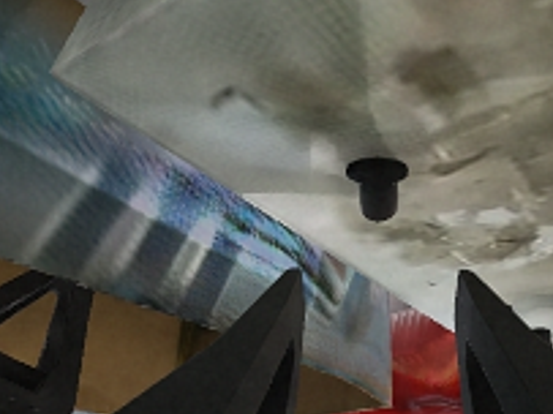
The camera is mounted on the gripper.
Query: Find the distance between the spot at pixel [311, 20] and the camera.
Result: roughly 8.9 cm
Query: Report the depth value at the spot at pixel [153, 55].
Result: roughly 10.4 cm
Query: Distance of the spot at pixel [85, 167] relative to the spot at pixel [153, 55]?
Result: roughly 12.0 cm
